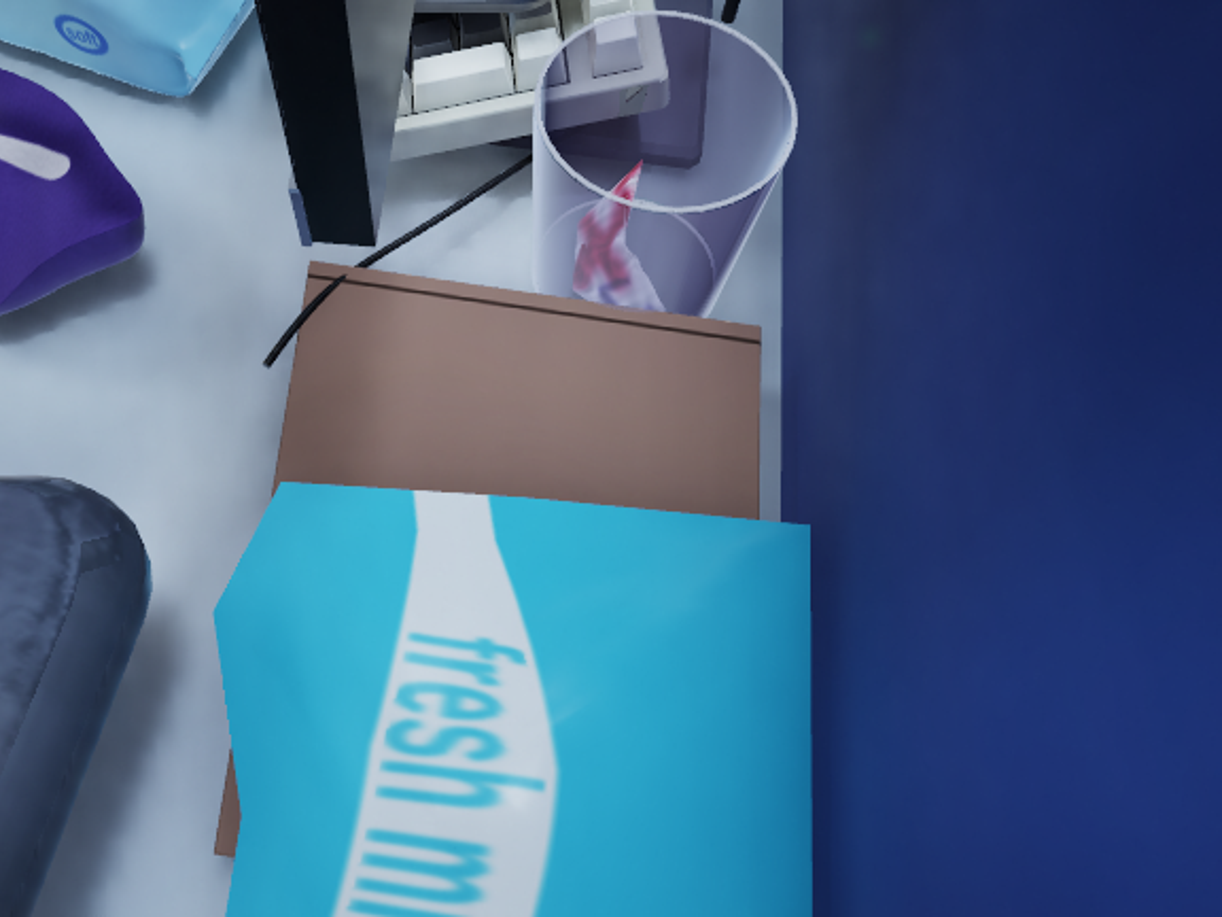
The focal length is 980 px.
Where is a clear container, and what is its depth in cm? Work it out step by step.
Location: (699, 215)
Endpoints: (649, 311), (674, 10)
Size in pixels = √((674 − 649)² + (311 − 10)²) = 302 px
Physical size ≈ 9.6 cm
Distance = focal length × physical size / size in pixels = 980 × 9.6 / 302 = 31.2 cm
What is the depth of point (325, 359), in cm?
32.7
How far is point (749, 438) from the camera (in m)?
0.32
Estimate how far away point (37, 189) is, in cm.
35.4
